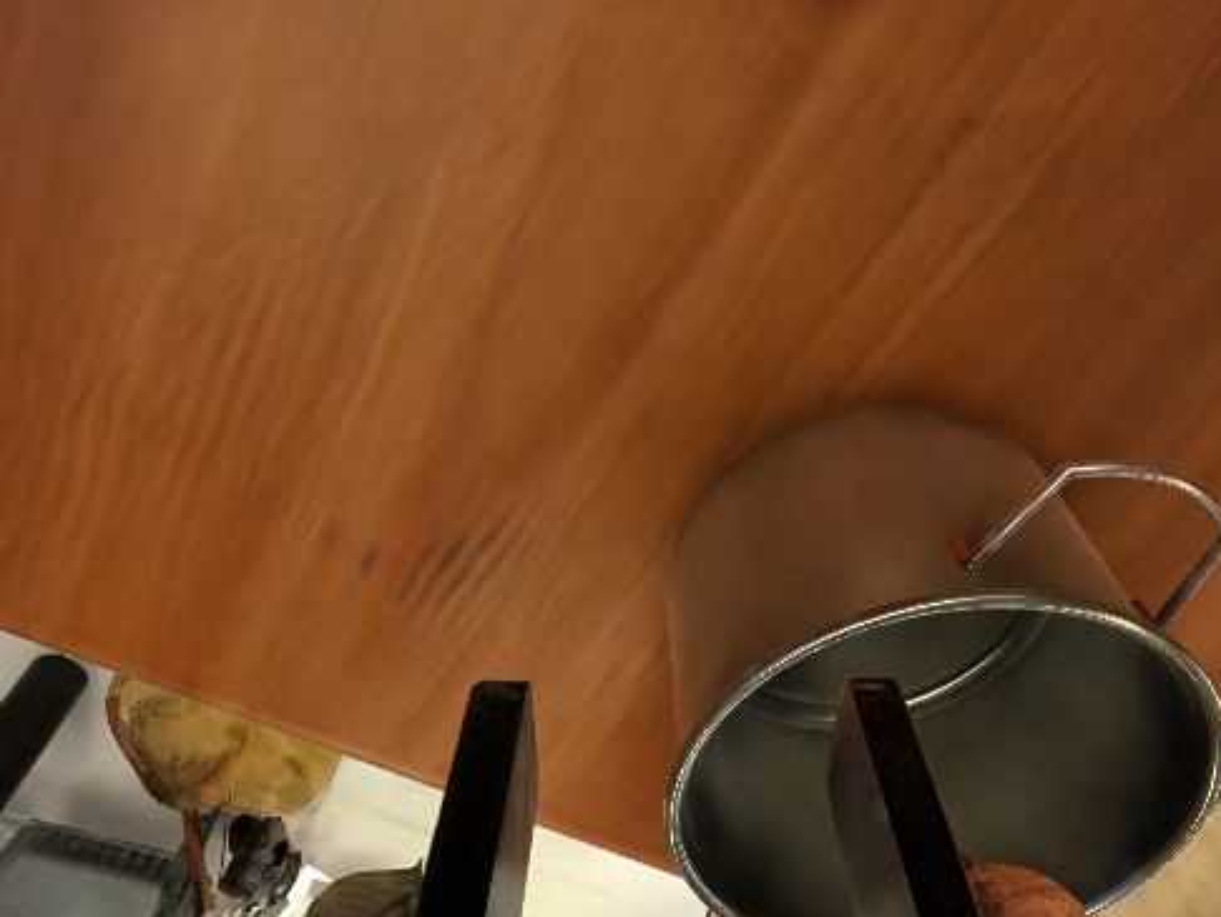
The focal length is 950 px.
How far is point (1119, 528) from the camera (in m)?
0.214
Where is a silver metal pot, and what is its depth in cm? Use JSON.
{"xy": [943, 508], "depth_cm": 16.2}
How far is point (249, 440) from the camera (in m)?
0.200
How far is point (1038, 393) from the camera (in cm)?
19.5
